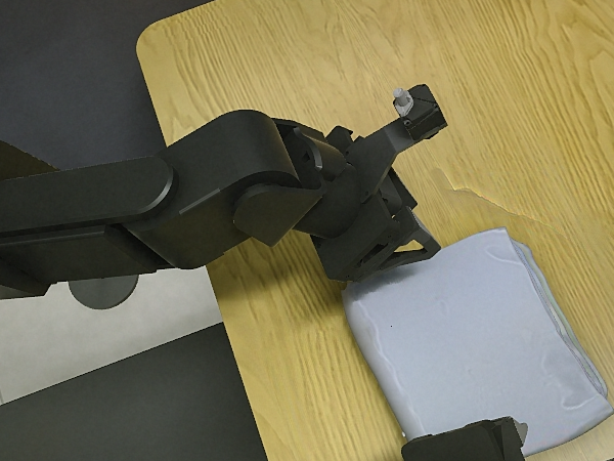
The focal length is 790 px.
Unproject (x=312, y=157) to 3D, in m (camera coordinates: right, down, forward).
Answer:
(0.004, -0.048, 0.518)

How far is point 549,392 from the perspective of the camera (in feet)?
2.048

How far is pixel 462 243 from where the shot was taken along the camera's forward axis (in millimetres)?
686

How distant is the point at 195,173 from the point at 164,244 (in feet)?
0.165

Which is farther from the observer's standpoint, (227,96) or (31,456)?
(31,456)

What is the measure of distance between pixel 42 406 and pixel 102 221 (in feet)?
2.646

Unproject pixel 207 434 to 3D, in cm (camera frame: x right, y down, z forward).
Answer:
(-14.8, 30.2, 116.3)

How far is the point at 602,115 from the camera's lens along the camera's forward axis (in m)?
0.746

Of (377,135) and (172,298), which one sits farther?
(172,298)

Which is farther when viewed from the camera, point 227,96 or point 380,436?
point 227,96

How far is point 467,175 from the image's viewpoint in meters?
0.737

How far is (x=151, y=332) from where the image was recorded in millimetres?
1489

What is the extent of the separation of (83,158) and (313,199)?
0.603 m

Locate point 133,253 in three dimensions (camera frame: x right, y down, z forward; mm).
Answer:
(-116, 15, 525)

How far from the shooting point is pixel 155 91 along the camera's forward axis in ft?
2.648

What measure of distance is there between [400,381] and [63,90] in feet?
1.731

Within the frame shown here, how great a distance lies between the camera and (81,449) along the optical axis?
117.4cm

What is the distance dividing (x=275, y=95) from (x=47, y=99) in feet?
0.950

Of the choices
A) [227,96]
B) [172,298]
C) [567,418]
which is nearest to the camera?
[567,418]

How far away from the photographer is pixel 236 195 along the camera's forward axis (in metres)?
0.486

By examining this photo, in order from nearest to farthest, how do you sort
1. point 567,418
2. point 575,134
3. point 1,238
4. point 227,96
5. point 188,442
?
point 1,238 < point 567,418 < point 575,134 < point 227,96 < point 188,442

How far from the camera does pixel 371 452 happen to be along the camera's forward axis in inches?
25.78

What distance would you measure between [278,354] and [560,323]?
0.241 m
